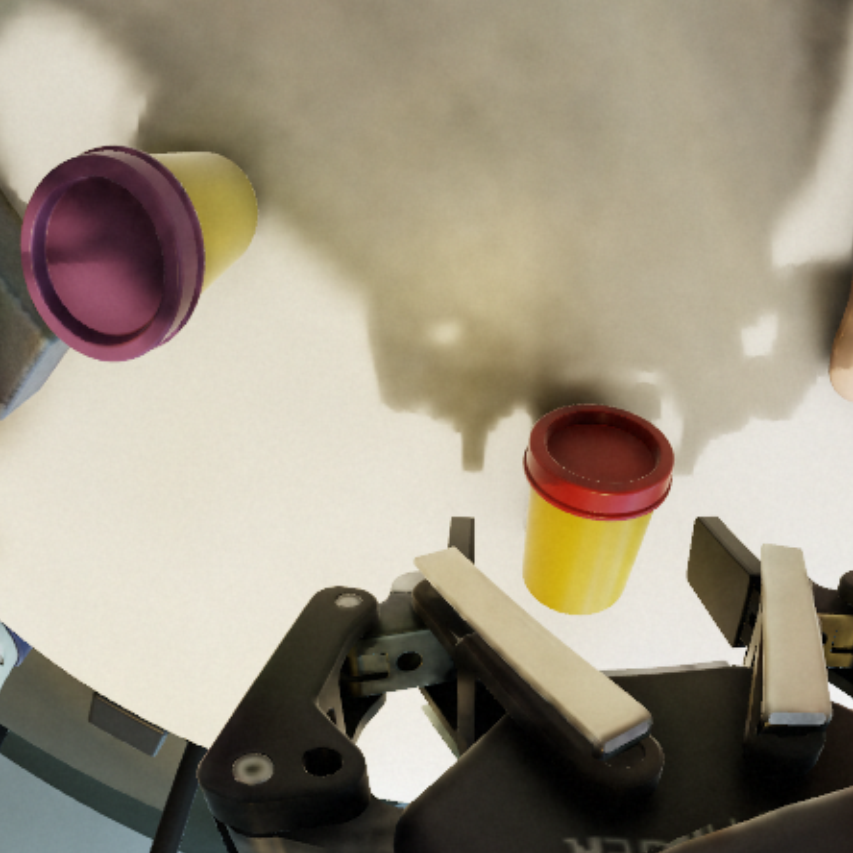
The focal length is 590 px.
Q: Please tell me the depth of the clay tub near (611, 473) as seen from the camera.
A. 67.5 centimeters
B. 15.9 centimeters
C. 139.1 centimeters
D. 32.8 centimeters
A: B
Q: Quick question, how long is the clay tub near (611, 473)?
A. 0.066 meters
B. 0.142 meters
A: A
